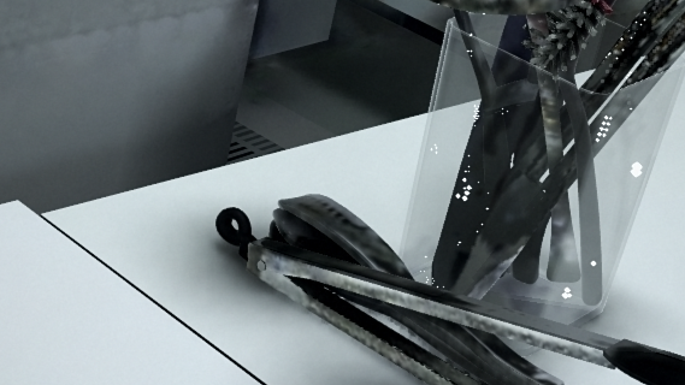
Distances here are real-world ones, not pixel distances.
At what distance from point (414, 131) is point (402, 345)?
27.8cm

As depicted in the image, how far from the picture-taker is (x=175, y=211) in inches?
40.14

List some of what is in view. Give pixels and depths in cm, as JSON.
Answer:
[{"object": "dish brush", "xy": [582, 17], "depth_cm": 85.4}]

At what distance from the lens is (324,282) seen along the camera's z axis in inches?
36.99

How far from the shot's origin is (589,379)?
3.114 feet

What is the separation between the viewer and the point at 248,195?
105.5 centimetres

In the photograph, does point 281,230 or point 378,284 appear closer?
point 378,284

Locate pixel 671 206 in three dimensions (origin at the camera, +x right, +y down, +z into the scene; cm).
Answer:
(21.8, 0.9, 116.5)

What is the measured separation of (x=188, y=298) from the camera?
938 mm

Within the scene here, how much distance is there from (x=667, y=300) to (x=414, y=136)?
0.220 metres

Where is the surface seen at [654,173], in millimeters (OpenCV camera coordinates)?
(214, -13, 1206)

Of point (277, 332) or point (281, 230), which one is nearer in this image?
point (277, 332)

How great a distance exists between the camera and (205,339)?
0.908 meters

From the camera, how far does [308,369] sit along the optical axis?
0.901 m

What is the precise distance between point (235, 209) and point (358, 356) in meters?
0.117

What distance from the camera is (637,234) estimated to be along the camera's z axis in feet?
3.667

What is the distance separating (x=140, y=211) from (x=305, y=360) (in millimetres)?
160
